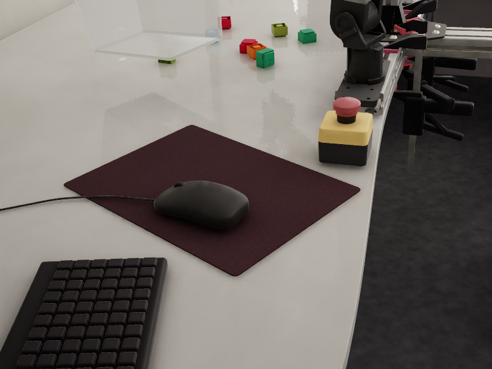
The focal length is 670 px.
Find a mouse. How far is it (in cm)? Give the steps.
Pixel: (213, 204)
Endpoints: (196, 222), (208, 181)
Apparent span = sqrt((208 - 196)^2 + (222 - 181)^2) = 43 px
True span ≈ 5.8 cm
Depth = focal length * true span / apparent span = 670 * 5.8 / 43 = 90.4 cm
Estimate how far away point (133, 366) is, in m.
0.634
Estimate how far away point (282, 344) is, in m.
0.674
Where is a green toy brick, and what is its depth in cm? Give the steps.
Pixel: (262, 56)
Endpoints: (264, 48), (265, 67)
Apparent span = sqrt((265 - 264)^2 + (67 - 48)^2) = 19 px
True span ≈ 4.0 cm
Depth = focal length * true span / apparent span = 670 * 4.0 / 19 = 141.1 cm
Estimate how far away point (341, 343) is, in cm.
67.0
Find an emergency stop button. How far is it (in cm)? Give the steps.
Pixel: (344, 145)
Endpoints: (342, 164), (349, 96)
Apparent span = sqrt((349 - 342)^2 + (164 - 96)^2) = 68 px
True span ≈ 9.9 cm
Depth = focal length * true span / apparent span = 670 * 9.9 / 68 = 97.5 cm
